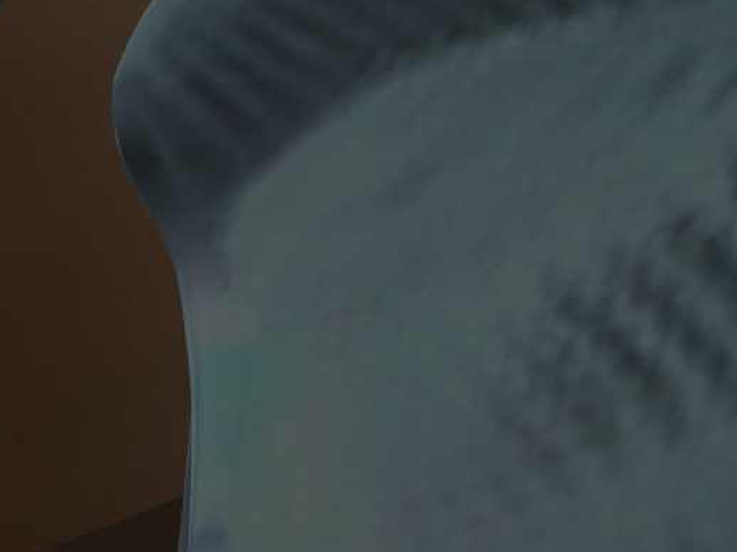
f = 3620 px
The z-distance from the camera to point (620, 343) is 53.8cm.
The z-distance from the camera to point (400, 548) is 54.0cm.
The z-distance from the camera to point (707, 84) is 55.0cm.
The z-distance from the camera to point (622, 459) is 52.7cm.
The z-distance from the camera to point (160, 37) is 62.2cm.
